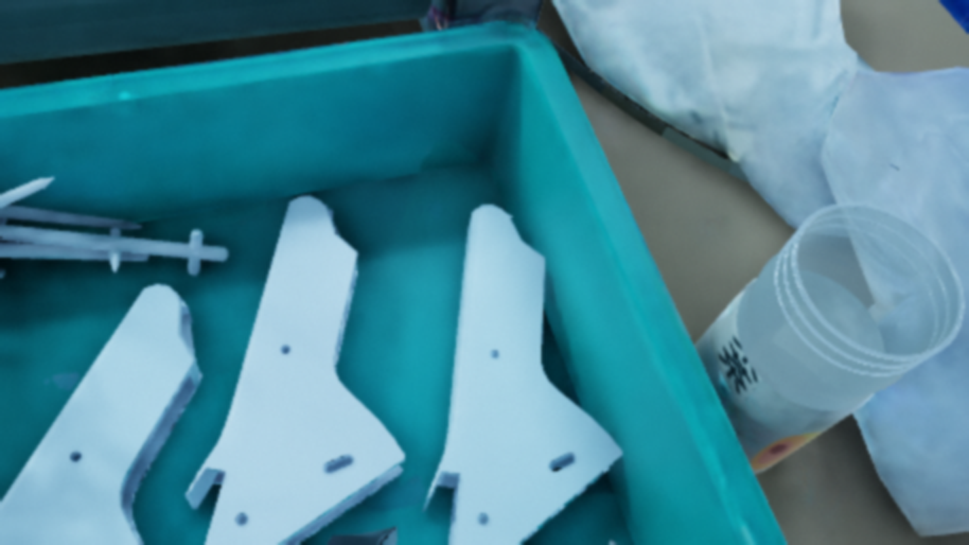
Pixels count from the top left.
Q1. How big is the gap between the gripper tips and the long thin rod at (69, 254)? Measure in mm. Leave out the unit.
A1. 218

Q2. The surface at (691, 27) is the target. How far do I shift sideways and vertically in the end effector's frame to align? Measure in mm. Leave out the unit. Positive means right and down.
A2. 99, -198

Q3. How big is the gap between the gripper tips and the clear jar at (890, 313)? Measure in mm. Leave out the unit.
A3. 165

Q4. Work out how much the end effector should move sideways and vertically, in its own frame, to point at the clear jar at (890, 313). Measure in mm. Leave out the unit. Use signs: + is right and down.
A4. 136, -58

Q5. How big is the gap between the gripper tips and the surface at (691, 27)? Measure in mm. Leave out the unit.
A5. 305

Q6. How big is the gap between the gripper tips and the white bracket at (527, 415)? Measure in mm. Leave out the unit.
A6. 106

